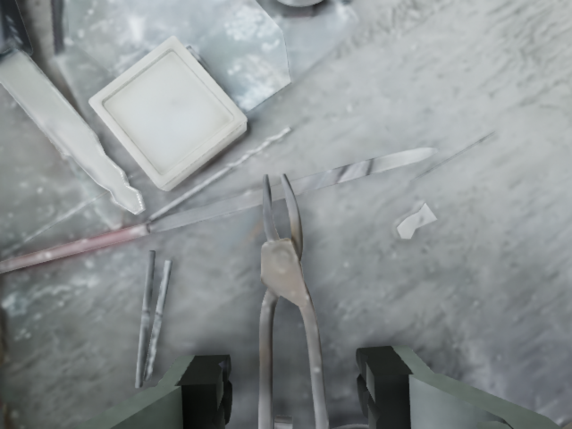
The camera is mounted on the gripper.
Input: Could you check if the small off-white flake @ (415, 219) is closer to the camera than 5 inches?
Output: Yes
Input: For this image, is the point at (393, 365) less than 1.5 inches away from the camera?
Output: No
Input: Compute the depth of the thin grey metal rod @ (150, 360) in camera coordinates. Answer in a sentence.
Output: The z-distance from the camera to the thin grey metal rod @ (150, 360) is 3.2 inches.
